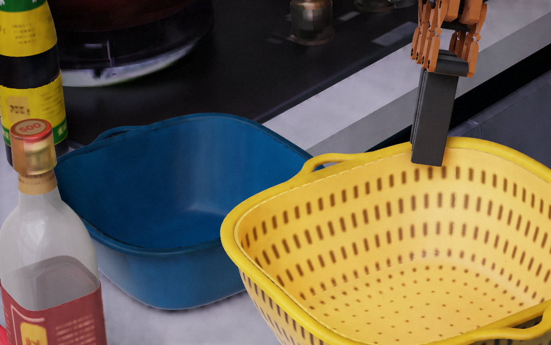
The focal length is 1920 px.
Query: Which would the camera see as farther away: point x=482, y=119 or point x=196, y=282?
Result: point x=482, y=119
Query: Would point x=503, y=65 be farther from the viewpoint than point x=19, y=309?
Result: yes
Query: Tell me the distance from the camera to point x=368, y=297. (in m)
Result: about 1.34 metres
Query: What's the distance to point x=499, y=40 from the camera position (m)?
Result: about 2.00 metres
Query: How far does point x=252, y=58 lie from the point of view of this shot (m)?
Result: about 1.97 metres
Query: What is the direct line distance between point x=196, y=282 and point x=252, y=58 (m)?
Result: about 0.48 metres
